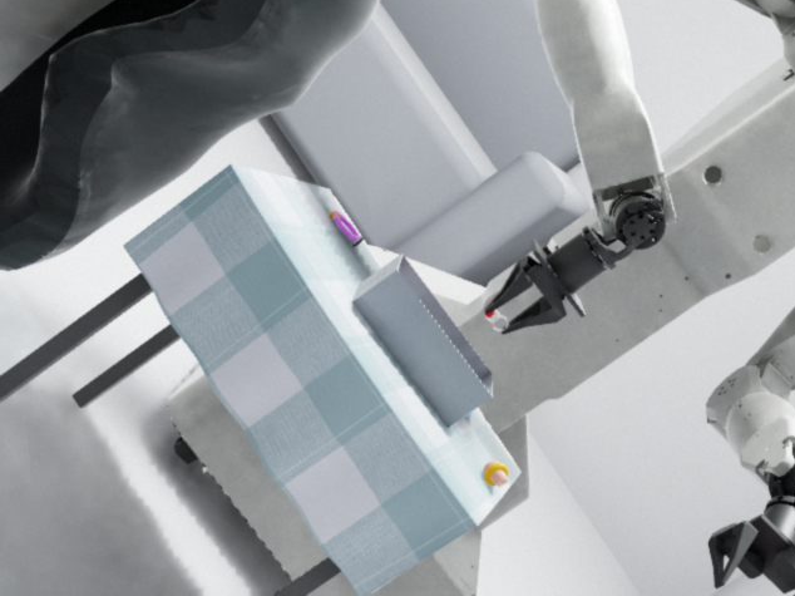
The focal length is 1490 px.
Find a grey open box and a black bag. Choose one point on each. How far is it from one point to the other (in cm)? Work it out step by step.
Grey open box: at (409, 335), depth: about 170.6 cm
Black bag: at (154, 40), depth: about 120.3 cm
Offset across the image: about 32.7 cm
Depth offset = 170.6 - 120.3 = 50.3 cm
Distance = sqrt(offset across the image^2 + depth offset^2) = sqrt(32.7^2 + 50.3^2) = 60.0 cm
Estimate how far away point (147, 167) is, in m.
1.337
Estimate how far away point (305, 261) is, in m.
1.637
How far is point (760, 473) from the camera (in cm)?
187.7
